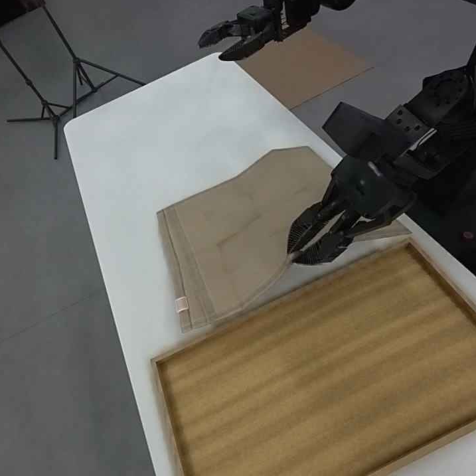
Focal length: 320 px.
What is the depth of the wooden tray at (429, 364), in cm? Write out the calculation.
Physical span ~ 48.4 cm
Opposite edges: (183, 456), (473, 318)
Apparent span = sqrt((473 - 183)**2 + (456 - 318)**2) = 321 px
Depth = focal length * physical span / apparent span = 320 * 48.4 / 321 = 48.2 cm
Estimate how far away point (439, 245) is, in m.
0.565
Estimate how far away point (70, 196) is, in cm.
201.9
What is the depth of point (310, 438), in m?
0.445
